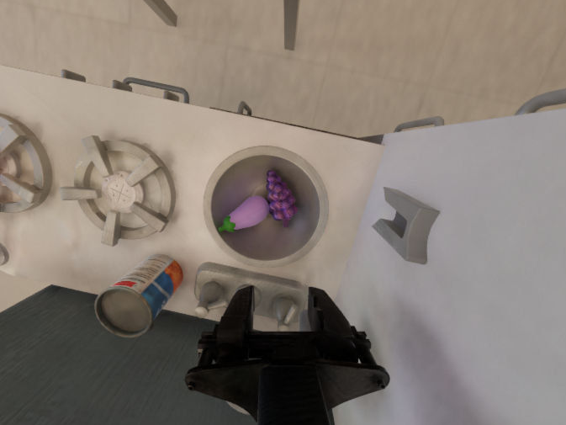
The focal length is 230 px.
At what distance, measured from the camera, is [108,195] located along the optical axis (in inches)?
10.78

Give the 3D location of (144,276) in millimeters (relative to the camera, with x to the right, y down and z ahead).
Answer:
(-165, 75, 259)

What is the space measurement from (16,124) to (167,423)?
1.281 feet

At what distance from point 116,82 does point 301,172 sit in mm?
276

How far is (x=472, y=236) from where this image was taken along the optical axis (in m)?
0.135

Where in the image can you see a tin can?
(134, 301)

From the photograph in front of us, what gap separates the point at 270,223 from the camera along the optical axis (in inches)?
13.86

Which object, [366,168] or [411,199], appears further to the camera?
[366,168]

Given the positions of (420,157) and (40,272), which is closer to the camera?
(420,157)

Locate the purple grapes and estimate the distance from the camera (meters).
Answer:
(282, 202), 0.305 meters

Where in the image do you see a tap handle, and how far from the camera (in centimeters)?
(208, 289), 28.5 centimeters

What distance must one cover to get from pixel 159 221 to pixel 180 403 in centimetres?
22.3

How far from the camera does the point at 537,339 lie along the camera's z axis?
3.82 inches

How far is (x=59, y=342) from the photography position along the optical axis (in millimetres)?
302

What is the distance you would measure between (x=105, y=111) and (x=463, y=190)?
1.195 ft

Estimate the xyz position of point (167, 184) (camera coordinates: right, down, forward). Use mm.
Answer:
(-145, -35, 272)

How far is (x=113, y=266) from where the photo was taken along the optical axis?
12.50 inches

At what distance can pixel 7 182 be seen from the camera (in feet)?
0.849

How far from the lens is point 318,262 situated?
1.022 feet

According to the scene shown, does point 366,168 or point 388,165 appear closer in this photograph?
point 388,165
